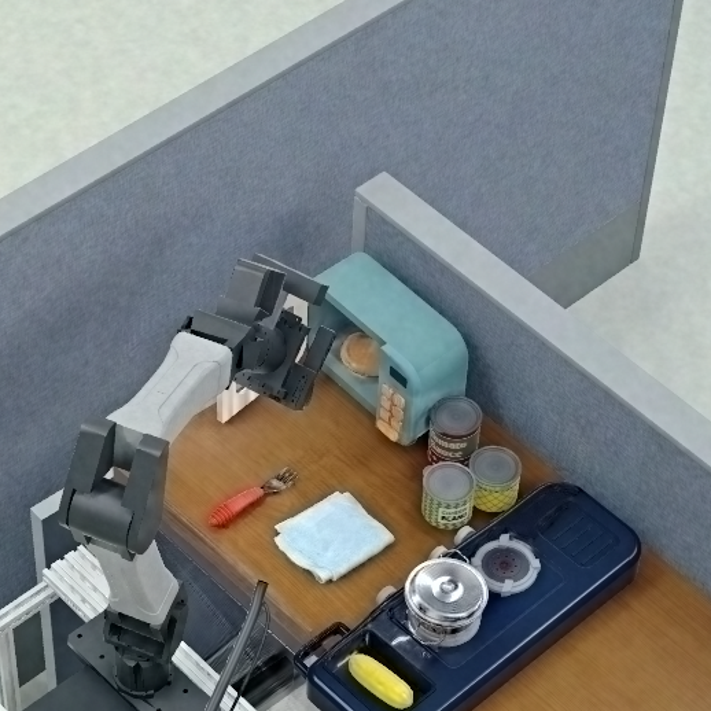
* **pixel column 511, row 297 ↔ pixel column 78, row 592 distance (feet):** 2
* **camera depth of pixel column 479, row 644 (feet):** 10
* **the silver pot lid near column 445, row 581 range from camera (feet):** 9
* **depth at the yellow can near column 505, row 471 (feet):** 10
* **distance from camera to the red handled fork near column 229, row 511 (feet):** 10
